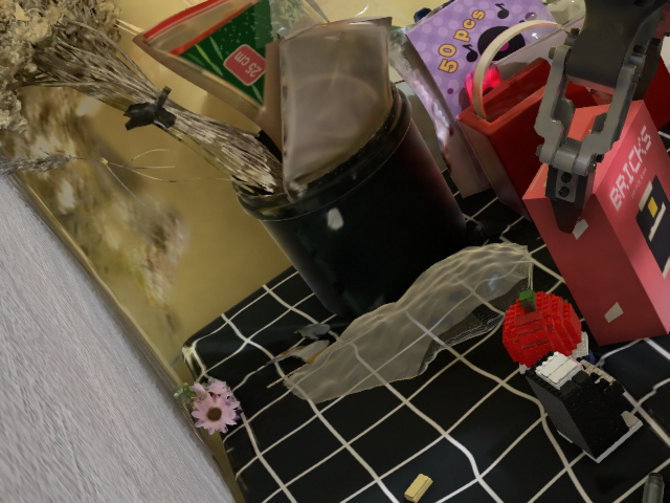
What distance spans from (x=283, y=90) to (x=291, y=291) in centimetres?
20.6

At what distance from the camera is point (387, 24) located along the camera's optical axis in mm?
763

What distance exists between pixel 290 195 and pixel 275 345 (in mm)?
138

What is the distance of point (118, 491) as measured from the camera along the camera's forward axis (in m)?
0.413

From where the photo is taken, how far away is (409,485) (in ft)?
2.163

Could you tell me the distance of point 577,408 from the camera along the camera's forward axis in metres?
0.583

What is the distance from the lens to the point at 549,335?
0.618m

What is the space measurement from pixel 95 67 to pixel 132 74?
0.082ft

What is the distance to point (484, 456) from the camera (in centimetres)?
64.7

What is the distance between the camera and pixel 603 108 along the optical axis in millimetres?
647

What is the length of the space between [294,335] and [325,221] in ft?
0.370

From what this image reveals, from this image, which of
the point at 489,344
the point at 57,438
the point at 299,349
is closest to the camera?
the point at 57,438

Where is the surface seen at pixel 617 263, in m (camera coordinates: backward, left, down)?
(-0.620, -0.149, 0.006)

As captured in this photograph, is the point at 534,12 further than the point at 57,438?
Yes

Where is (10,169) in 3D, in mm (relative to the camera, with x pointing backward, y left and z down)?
(-695, 191, -49)

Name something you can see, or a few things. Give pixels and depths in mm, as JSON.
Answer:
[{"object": "clear plastic bag", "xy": [499, 272], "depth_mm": 719}, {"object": "pink artificial flower", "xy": [215, 416], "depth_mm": 781}]

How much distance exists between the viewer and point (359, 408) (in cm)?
73.6

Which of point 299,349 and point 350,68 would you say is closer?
point 350,68
